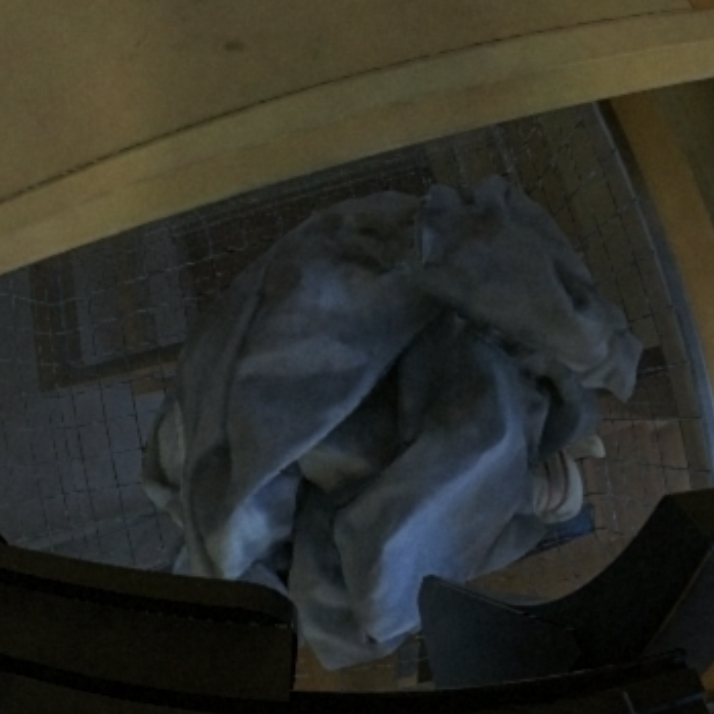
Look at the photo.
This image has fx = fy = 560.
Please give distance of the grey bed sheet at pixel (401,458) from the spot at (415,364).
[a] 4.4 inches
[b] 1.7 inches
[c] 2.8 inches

c

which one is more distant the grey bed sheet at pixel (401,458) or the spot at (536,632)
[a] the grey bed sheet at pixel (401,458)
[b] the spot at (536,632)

a

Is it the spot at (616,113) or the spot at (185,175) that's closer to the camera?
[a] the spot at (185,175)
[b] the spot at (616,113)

a

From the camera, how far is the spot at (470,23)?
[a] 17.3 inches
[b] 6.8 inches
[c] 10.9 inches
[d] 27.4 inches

b

